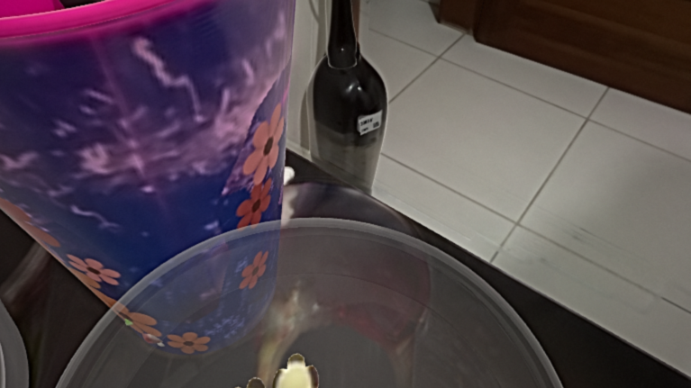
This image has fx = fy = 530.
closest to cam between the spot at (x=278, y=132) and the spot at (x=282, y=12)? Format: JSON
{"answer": "spot at (x=282, y=12)"}

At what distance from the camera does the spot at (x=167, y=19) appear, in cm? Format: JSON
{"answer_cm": 8.1}

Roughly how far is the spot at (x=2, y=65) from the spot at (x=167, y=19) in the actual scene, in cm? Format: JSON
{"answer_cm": 2.4}

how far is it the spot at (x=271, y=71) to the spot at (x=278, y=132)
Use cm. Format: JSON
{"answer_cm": 2.4}

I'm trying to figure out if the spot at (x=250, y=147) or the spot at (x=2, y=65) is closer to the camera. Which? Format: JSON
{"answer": "spot at (x=2, y=65)"}

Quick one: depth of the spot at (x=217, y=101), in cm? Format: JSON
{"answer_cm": 10.1}

